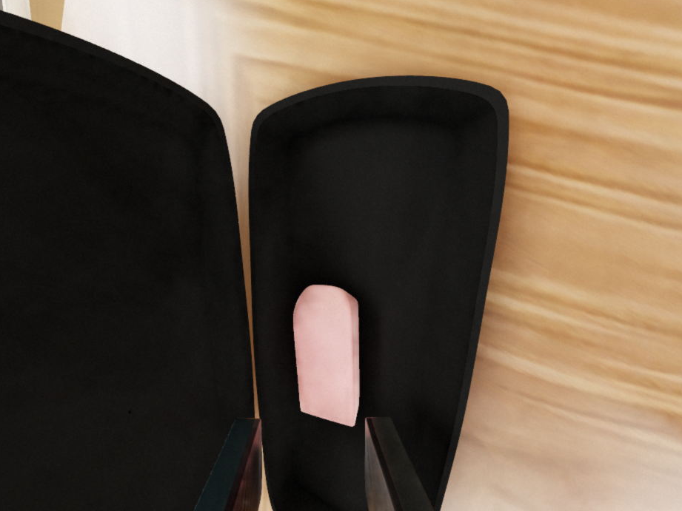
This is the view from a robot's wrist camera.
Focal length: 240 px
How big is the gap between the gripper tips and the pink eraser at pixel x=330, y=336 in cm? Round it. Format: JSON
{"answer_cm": 3}
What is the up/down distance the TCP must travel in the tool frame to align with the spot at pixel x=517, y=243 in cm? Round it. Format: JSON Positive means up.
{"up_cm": 6}
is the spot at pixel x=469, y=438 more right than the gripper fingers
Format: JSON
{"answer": true}
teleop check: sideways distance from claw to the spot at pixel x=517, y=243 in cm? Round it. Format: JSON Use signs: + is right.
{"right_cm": 6}
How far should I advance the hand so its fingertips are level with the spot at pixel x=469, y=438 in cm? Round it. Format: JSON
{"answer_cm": 3}
